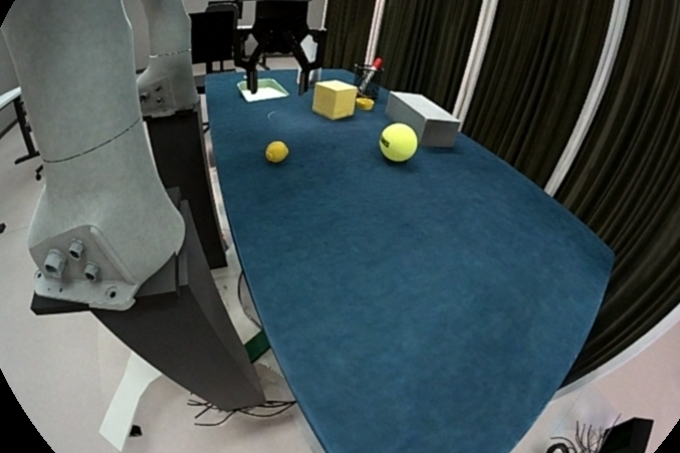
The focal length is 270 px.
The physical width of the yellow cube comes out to 0.098m.
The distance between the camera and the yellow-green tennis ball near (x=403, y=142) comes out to 0.439m.
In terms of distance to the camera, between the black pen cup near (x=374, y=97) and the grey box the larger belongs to the black pen cup.
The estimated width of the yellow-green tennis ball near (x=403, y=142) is 0.063m.
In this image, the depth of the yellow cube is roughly 0.566m.
